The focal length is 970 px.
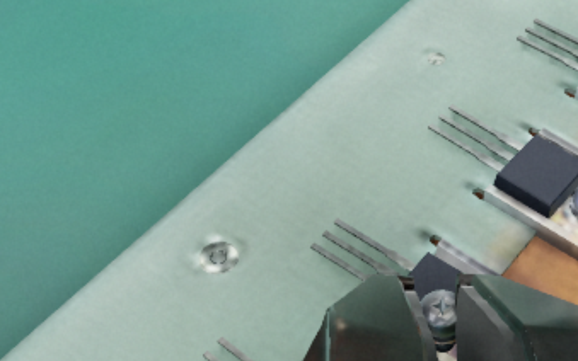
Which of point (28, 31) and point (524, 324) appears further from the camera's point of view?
point (28, 31)

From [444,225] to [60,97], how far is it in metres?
0.07

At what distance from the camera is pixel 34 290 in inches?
5.44

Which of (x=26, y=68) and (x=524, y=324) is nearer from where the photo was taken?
(x=524, y=324)

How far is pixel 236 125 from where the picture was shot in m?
0.16

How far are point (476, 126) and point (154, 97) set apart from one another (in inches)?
2.09

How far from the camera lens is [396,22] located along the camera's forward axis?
0.518 feet

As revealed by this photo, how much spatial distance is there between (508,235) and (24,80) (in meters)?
0.08

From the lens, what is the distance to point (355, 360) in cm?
7.3

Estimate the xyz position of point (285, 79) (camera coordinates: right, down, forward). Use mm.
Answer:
(-1, -17, 162)

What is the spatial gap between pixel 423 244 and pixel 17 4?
0.295 ft

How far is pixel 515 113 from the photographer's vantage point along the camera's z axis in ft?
0.47

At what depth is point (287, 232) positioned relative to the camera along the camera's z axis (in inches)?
5.22

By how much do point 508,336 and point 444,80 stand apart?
0.08m

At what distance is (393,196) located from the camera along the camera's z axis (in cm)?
13.6

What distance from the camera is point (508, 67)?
0.15 meters

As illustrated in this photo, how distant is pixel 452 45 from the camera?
0.15 meters

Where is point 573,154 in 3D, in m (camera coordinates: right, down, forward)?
(0.041, -0.004, 0.137)

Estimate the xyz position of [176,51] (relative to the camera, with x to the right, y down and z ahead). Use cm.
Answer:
(-1.9, -2.2, 16.7)
